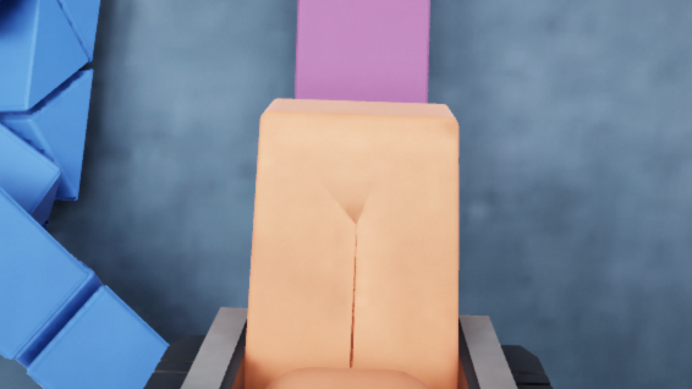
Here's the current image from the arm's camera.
(1) Order pixel (26, 122) and pixel (283, 159) by distance to the camera: which is closest?
1. pixel (283, 159) 2. pixel (26, 122)
Solution: 1.
(2) how far between the orange block near (323, 289) and pixel (121, 335)
1. 3.1 in 2. 2.0 in 3. 4.8 in
Solution: 1.
(3) Need depth of the orange block near (323, 289) from the camera.
1. 5.3 in 2. 2.6 in 3. 1.3 in
Solution: 1.
(4) how far away is pixel (434, 255) from the camera in this shot
1. 3.5 in 2. 5.4 in 3. 2.3 in 4. 8.2 in
Solution: 2.
(5) Relative to the camera, is pixel (58, 181) nearer than pixel (341, 188)?
1. No 2. Yes
Solution: 1.
(6) How far does the camera sit from pixel (121, 335)?
1. 3.9 in 2. 7.8 in 3. 11.1 in 4. 5.5 in
Solution: 2.
(7) From this vantage point, how far off is pixel (97, 323)?
1. 17.2 in 2. 5.1 in 3. 7.7 in 4. 11.5 in
Solution: 3.
